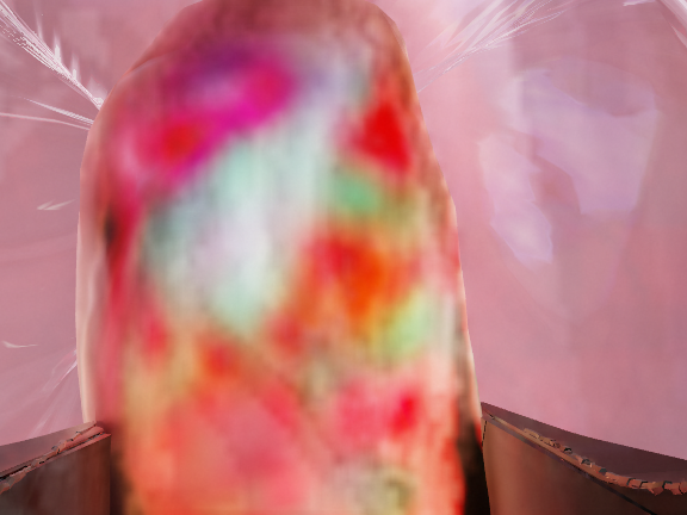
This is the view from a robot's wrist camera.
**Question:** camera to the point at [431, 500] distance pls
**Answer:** 10.0 cm

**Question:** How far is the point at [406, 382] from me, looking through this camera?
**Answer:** 10.1 cm

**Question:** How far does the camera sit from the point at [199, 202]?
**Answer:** 10.5 cm

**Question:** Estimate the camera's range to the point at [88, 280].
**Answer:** 11.4 cm

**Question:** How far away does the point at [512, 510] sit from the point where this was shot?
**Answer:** 9.7 cm

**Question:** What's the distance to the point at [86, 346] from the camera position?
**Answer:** 11.0 cm

